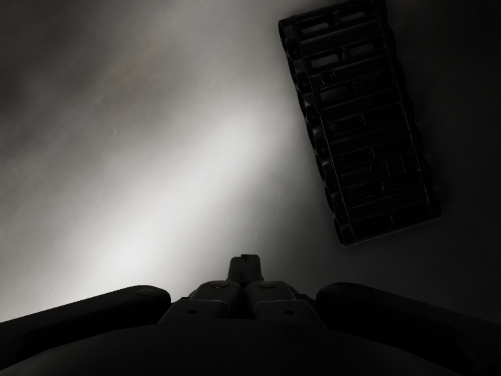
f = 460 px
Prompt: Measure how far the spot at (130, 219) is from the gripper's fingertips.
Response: approx 163 mm

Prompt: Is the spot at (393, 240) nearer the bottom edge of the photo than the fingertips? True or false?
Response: False.

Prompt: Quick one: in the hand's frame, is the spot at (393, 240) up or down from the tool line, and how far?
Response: It's 15 mm down in the gripper's frame.

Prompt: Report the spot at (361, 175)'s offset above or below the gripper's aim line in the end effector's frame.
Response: It's 31 mm up.

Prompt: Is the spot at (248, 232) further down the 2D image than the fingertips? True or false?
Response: False.

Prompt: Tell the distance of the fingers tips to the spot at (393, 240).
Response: Looks like 176 mm.

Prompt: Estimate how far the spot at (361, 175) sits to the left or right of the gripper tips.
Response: Around 71 mm right.

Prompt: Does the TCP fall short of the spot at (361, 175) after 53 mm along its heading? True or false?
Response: True

